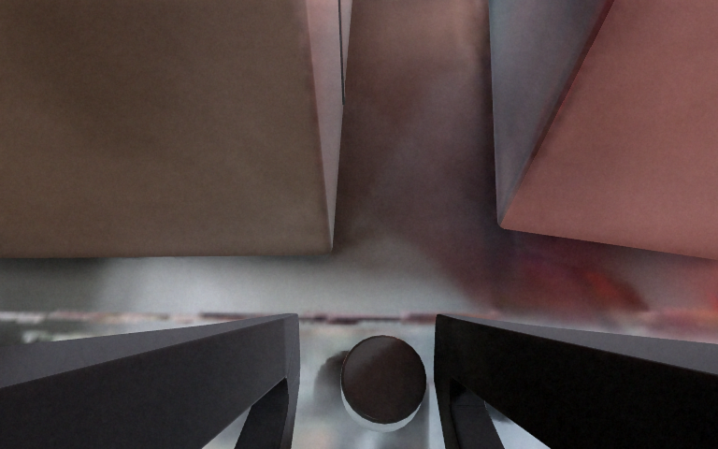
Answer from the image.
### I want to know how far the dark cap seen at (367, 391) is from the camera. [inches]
Roughly 3.2 inches from the viewpoint.

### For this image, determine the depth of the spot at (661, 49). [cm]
It's about 6.5 centimeters away.

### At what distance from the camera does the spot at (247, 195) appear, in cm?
It's roughly 8.7 centimeters from the lens.

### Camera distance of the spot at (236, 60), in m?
I'd estimate 0.060 meters.

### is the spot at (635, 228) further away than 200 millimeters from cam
nope

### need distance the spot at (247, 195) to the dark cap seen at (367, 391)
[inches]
About 1.8 inches.

